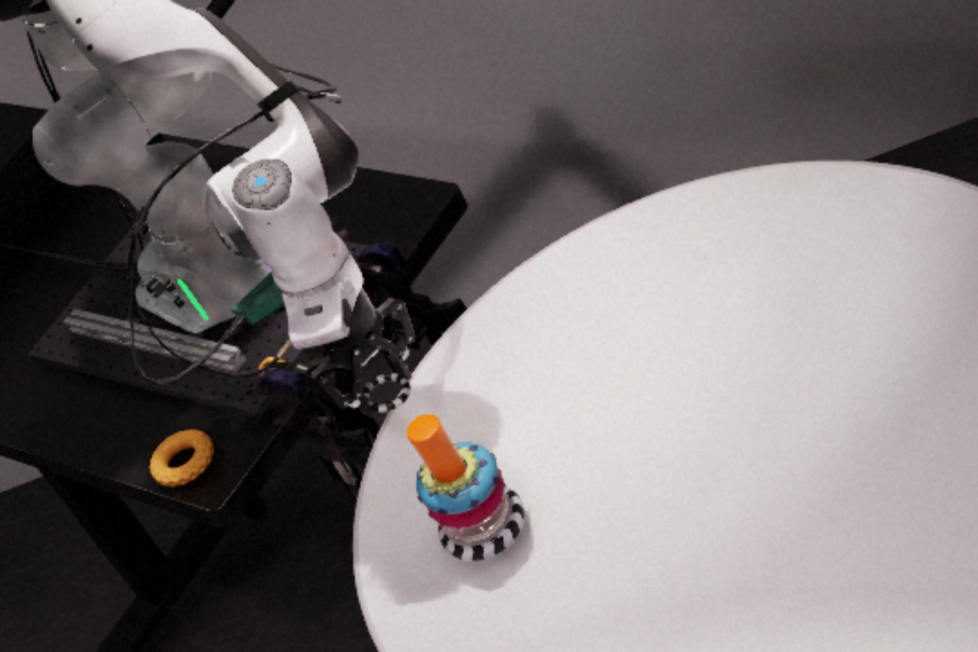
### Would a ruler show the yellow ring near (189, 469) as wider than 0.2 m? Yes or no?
No

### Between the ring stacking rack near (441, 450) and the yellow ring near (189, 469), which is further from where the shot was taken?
The yellow ring

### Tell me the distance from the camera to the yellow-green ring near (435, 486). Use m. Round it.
2.5 m

